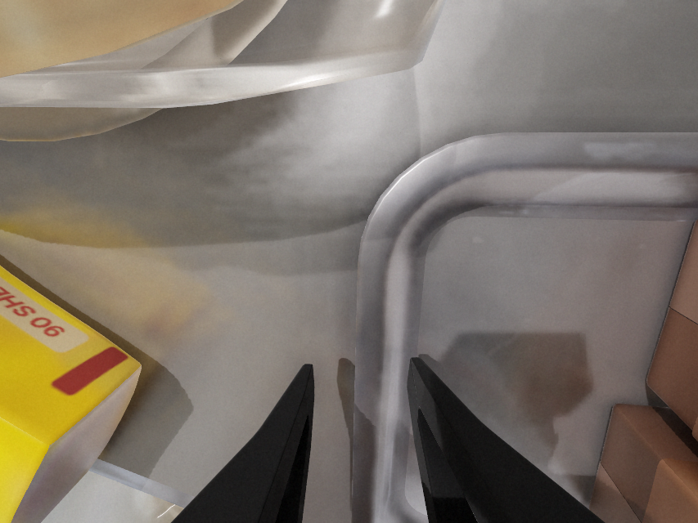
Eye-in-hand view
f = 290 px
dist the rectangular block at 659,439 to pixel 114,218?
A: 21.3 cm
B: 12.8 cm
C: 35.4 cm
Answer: A
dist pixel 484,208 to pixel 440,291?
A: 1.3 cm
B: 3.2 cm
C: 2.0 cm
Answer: B
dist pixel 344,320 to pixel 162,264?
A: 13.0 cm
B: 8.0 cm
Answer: B
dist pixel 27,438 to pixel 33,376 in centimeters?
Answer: 2.1 cm
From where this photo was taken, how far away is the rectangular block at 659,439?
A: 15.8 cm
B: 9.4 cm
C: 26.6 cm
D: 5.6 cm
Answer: B
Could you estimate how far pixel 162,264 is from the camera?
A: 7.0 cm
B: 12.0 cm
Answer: B
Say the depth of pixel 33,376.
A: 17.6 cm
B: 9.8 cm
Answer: B
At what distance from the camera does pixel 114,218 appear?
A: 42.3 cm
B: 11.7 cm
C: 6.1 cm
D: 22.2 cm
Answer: B
